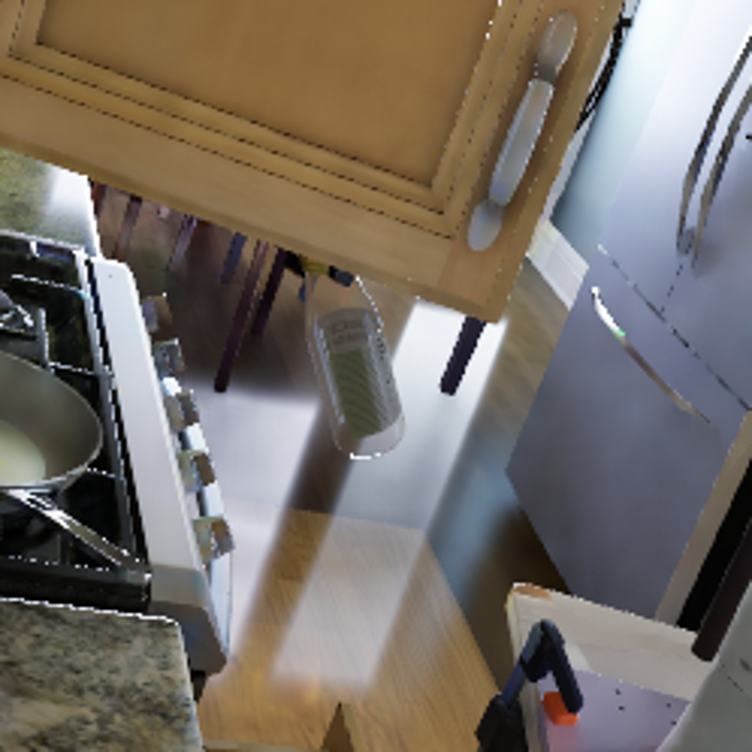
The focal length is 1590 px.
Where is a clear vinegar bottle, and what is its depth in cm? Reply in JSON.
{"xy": [357, 372], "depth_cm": 111.9}
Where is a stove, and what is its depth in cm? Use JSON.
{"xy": [83, 279], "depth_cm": 192.6}
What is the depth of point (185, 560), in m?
1.439
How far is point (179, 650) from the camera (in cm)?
134.4
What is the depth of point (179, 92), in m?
0.804
